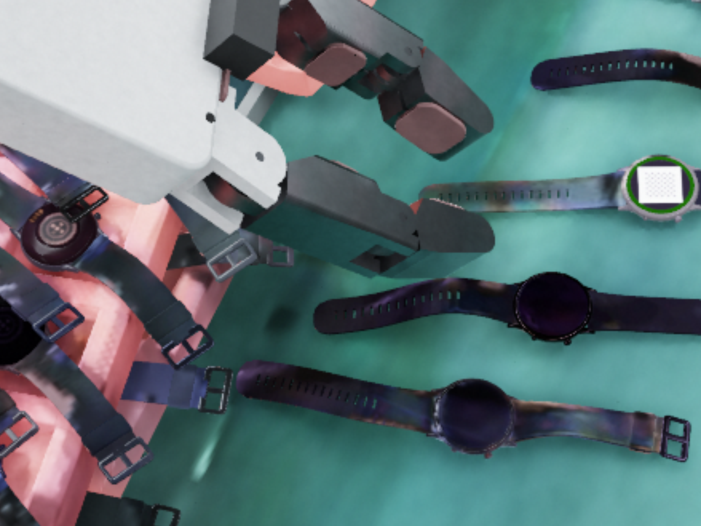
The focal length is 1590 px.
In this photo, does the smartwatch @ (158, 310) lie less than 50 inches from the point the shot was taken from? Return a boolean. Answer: true
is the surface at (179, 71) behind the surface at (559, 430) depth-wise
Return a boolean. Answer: false
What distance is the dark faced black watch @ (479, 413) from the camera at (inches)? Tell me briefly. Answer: Roughly 33.4 inches.
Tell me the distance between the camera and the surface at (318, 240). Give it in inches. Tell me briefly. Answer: 28.6 inches or so.
